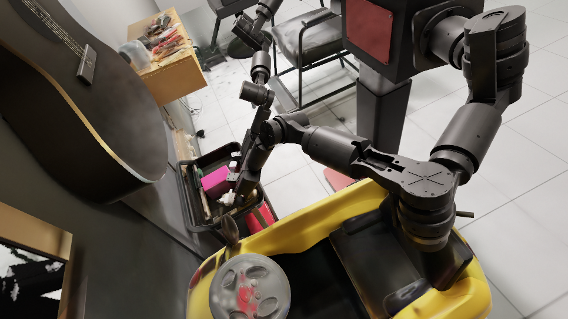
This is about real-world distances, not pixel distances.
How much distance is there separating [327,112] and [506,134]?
3.792ft

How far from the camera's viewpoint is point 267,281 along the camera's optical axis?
0.546 m

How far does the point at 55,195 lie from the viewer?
44.1 centimetres

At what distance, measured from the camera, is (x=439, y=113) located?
6.083ft

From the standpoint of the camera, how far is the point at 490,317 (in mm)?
1140

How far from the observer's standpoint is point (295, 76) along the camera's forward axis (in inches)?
98.39

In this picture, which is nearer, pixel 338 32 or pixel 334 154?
pixel 334 154

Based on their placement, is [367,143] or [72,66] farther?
[72,66]

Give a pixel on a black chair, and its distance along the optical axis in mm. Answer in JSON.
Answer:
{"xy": [321, 38], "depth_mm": 1635}

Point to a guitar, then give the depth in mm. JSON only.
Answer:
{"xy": [83, 118], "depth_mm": 430}

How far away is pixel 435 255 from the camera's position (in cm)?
54.9

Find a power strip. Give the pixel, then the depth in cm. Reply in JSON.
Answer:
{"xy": [180, 138], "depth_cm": 132.9}

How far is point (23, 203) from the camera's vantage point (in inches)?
14.90

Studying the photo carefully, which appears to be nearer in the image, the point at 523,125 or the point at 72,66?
the point at 72,66

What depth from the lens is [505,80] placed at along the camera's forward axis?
1.584 ft

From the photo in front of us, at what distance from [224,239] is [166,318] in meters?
0.442

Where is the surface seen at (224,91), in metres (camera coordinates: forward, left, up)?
(2.622, 0.613, 0.699)

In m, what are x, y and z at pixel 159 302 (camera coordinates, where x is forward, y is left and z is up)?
(0.594, 0.289, -0.332)

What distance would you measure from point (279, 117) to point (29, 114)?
43.4cm

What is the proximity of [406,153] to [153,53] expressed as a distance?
63.34 inches
